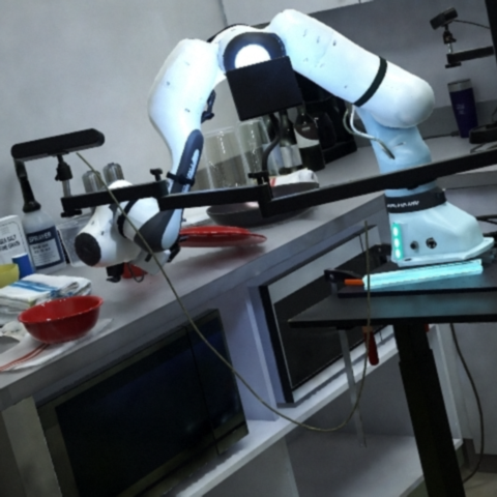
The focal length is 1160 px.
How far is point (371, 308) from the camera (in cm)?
232.8
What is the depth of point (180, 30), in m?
3.658
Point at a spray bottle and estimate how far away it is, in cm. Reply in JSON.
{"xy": [34, 232], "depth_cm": 301.0}
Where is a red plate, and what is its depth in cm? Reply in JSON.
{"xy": [242, 238], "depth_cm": 276.6}
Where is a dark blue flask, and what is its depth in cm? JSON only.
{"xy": [460, 91], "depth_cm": 367.5}
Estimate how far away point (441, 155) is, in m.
3.484
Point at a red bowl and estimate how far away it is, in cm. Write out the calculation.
Position in the image: (53, 328)
Opposite edges: (24, 328), (99, 313)
Size in pixels = sqrt((99 - 24)^2 + (328 - 313)^2) = 76 px
Physical size: about 14.3 cm
Depth = focal length * physical size / size in pixels = 1160 * 14.3 / 76 = 218.3 cm
